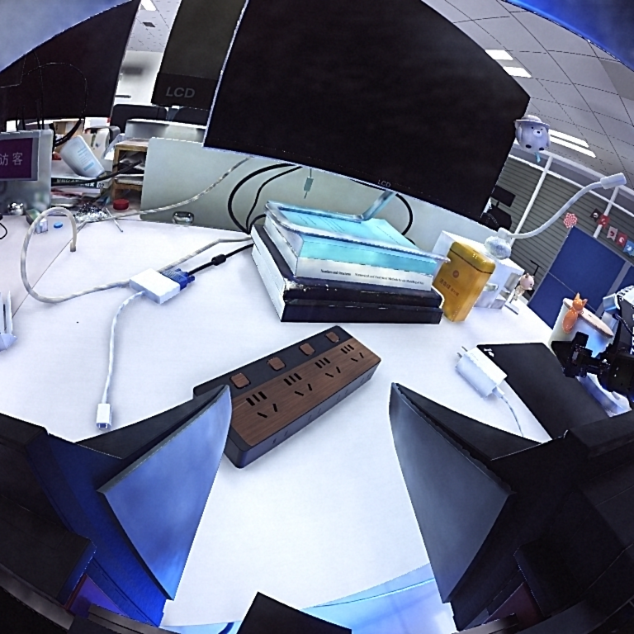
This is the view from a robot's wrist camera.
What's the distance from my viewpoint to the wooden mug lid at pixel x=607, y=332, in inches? 12.1 in
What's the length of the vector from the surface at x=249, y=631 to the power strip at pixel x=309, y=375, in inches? 10.4 in
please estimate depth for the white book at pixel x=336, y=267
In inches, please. 16.3 in
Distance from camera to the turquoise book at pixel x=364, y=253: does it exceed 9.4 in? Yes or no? yes
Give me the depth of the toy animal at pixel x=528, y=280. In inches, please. 27.3 in
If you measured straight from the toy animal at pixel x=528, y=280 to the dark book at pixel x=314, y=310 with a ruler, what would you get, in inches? 25.3 in
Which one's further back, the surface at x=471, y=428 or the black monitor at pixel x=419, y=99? the black monitor at pixel x=419, y=99
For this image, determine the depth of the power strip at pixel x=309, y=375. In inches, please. 11.1 in
